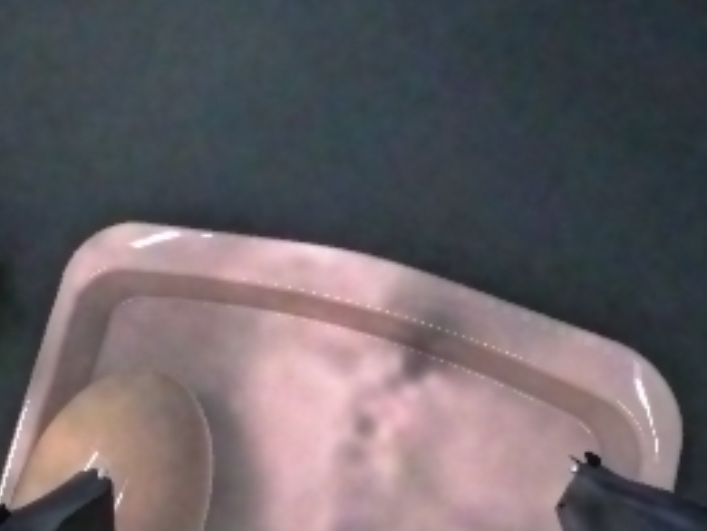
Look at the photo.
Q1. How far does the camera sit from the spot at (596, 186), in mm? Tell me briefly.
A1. In camera coordinates, the spot at (596, 186) has a depth of 164 millimetres.

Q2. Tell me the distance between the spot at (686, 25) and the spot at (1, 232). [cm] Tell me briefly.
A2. The spot at (1, 232) lies at a distance from the spot at (686, 25) of about 18.7 centimetres.

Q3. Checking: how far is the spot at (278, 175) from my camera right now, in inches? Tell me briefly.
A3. The spot at (278, 175) is at a depth of 6.7 inches.

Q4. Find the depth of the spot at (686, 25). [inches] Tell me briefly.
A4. Looking through the camera, the spot at (686, 25) is about 6.5 inches away.

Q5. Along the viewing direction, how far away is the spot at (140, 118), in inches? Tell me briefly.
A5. From the viewpoint of this photo, the spot at (140, 118) is 6.9 inches away.

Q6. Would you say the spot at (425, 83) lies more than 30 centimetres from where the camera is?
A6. No

